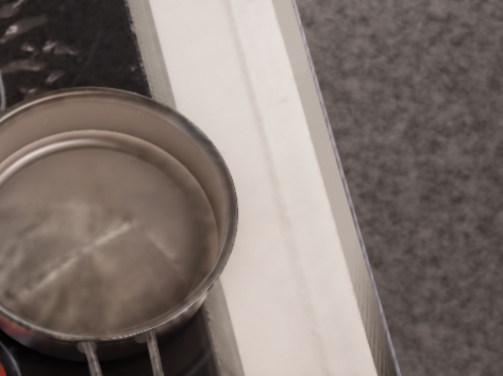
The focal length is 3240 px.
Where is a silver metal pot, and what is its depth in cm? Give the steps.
Pixel: (50, 238)
Edges: (18, 341), (155, 100)
Apparent span = sqrt((155 - 18)**2 + (341 - 100)**2) = 277 px
Actual span ~ 9.7 cm
Depth = focal length * actual span / apparent span = 3240 * 9.7 / 277 = 113.5 cm
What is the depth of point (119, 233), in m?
1.118
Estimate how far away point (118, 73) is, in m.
1.150
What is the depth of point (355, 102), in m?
1.870
